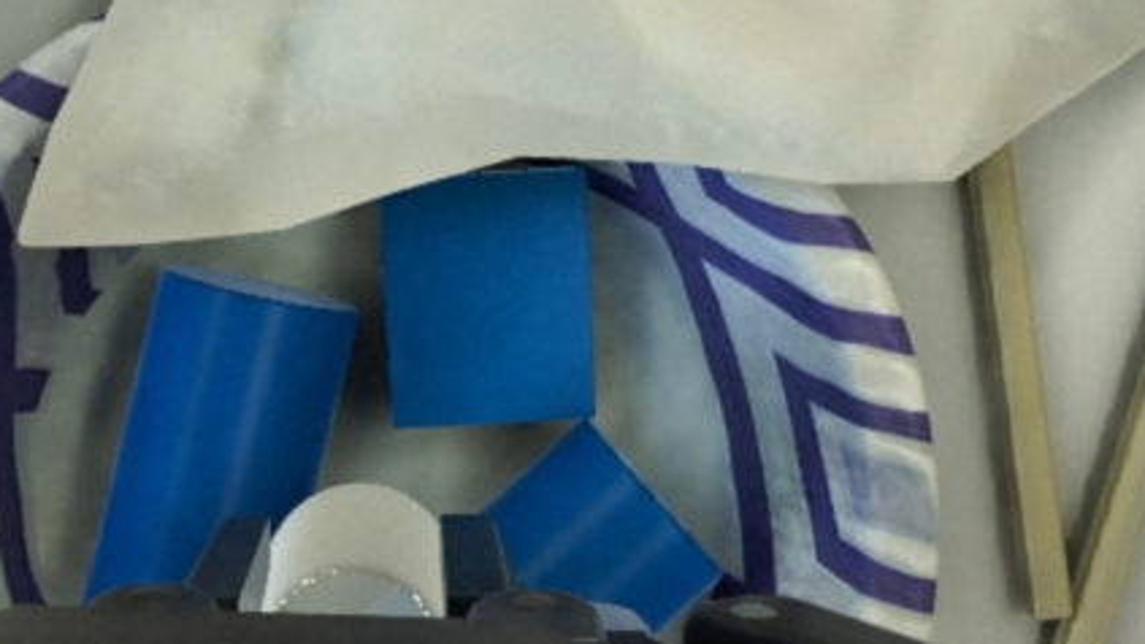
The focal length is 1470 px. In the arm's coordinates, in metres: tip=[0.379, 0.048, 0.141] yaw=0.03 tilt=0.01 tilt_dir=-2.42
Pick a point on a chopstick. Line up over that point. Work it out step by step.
Chopstick: pixel (1027, 450)
Spot straight below the gripper: (370, 513)
Offset right in the image: about 0.099 m
Offset up in the image: about 0.011 m
Image right, in the arm's axes = (cos(yaw), sin(yaw)) = (cos(0.03), sin(0.03)) = (1.000, 0.030)
Image up, in the arm's axes = (-sin(yaw), cos(yaw)) = (-0.030, 1.000)
Move = offset right * image right + offset up * image up = 0.099 * (1.000, 0.030) + 0.011 * (-0.030, 1.000) = (0.099, 0.014) m
Goal = tip + move = (0.379, 0.048) + (0.099, 0.014) = (0.478, 0.062) m
Length of the move = sqrt(0.099^2 + 0.014^2) = 0.100 m
Lined up to begin with (within 0.02 m)? 0.100 >= 0.02, so no
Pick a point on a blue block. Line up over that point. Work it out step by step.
Blue block: pixel (507, 347)
Spot straight below the gripper: (370, 513)
Offset right in the image: about 0.020 m
Offset up in the image: about 0.027 m
Image right, in the arm's axes = (cos(yaw), sin(yaw)) = (cos(0.03), sin(0.03)) = (1.000, 0.030)
Image up, in the arm's axes = (-sin(yaw), cos(yaw)) = (-0.030, 1.000)
Move = offset right * image right + offset up * image up = 0.020 * (1.000, 0.030) + 0.027 * (-0.030, 1.000) = (0.019, 0.028) m
Goal = tip + move = (0.379, 0.048) + (0.019, 0.028) = (0.398, 0.076) m
Length of the move = sqrt(0.019^2 + 0.028^2) = 0.034 m
Lined up to begin with (within 0.02 m)? 0.034 >= 0.02, so no
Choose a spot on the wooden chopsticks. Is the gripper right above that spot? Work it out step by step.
Wooden chopsticks: pixel (1124, 529)
Spot straight below the gripper: (370, 513)
Offset right in the image: about 0.113 m
Offset up in the image: about -0.001 m
Image right, in the arm's axes = (cos(yaw), sin(yaw)) = (cos(0.03), sin(0.03)) = (1.000, 0.030)
Image up, in the arm's axes = (-sin(yaw), cos(yaw)) = (-0.030, 1.000)
Move = offset right * image right + offset up * image up = 0.113 * (1.000, 0.030) + (-0.001) * (-0.030, 1.000) = (0.113, 0.002) m
Goal = tip + move = (0.379, 0.048) + (0.113, 0.002) = (0.492, 0.050) m
Length of the move = sqrt(0.113^2 + 0.002^2) = 0.113 m
Lined up (within 0.02 m)? 0.113 >= 0.02, so no
